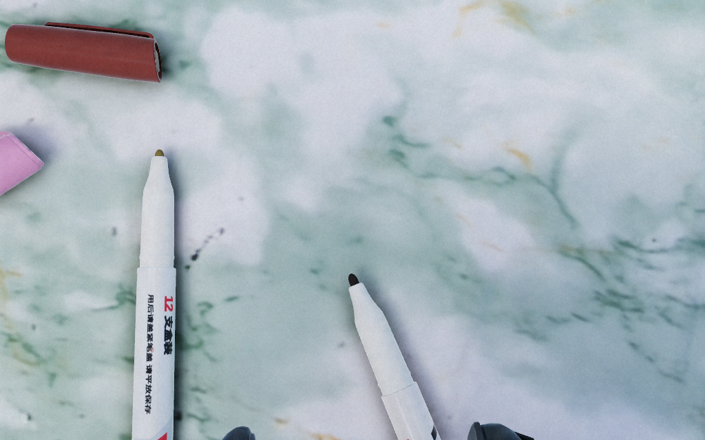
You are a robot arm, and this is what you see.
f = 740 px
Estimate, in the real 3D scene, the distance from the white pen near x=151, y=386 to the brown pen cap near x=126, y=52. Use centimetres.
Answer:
8.9
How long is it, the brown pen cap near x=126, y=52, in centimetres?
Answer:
4.2
